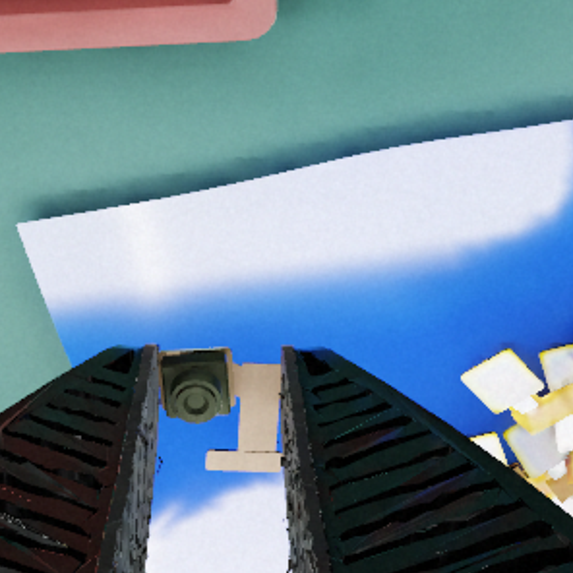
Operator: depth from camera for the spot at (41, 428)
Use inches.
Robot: 5.3
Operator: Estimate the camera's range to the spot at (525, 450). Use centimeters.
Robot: 19.6
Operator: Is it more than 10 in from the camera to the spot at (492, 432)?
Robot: no
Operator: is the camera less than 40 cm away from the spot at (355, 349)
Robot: yes
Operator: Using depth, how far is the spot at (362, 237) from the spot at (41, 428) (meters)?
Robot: 0.058
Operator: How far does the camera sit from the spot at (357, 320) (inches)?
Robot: 7.3
